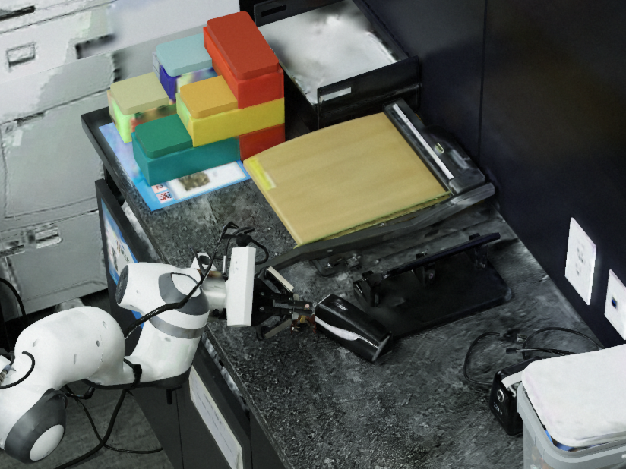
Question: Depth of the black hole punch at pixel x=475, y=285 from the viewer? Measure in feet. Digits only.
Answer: 12.5

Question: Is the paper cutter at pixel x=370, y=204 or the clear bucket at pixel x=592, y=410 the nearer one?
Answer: clear bucket

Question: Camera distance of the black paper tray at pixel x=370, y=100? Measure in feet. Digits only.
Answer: 13.5

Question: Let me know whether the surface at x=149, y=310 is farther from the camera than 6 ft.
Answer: yes

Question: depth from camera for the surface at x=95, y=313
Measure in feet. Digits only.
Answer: 10.5

